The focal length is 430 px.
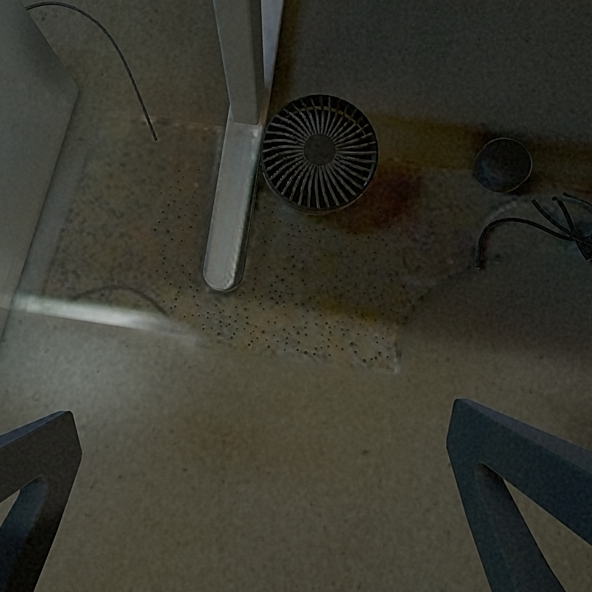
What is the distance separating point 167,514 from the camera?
2.331 feet

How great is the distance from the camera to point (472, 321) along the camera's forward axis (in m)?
0.801

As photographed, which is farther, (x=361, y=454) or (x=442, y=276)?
(x=442, y=276)

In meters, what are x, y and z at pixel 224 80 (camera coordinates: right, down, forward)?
(-0.144, -0.430, 0.879)

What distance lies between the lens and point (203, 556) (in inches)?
27.55

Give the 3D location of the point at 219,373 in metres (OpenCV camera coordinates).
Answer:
(-0.136, 0.137, 0.762)

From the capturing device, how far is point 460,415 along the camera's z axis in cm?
9.8

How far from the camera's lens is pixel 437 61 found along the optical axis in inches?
35.74

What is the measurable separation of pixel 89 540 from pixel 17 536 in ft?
2.525

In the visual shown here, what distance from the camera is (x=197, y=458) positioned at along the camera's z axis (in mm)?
731

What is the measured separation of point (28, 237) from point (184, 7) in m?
0.567

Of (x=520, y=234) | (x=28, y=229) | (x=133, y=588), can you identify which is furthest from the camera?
(x=520, y=234)

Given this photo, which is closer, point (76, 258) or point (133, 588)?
point (133, 588)

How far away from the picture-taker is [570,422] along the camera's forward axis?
772 millimetres

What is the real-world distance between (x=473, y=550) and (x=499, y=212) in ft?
1.981

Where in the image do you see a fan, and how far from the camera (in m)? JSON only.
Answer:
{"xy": [304, 163], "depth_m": 0.758}

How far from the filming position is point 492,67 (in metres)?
0.910

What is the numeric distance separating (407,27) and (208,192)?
21.16 inches
